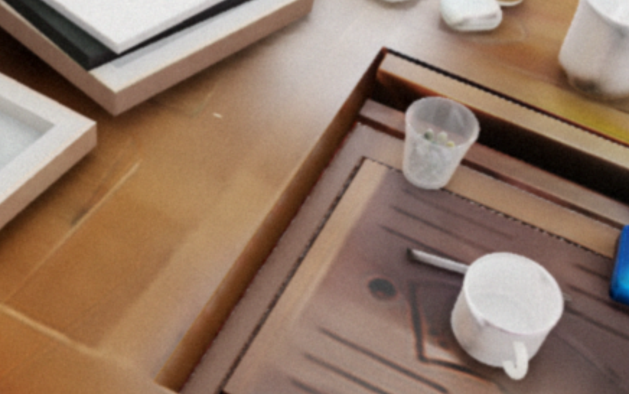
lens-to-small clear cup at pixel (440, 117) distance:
837 millimeters
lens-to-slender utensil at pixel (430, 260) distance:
775 millimeters
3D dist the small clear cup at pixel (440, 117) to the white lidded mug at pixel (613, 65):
171 millimeters
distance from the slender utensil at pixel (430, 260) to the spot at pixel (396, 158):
130 millimeters
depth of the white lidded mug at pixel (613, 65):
856 millimeters
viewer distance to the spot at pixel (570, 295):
779 millimeters
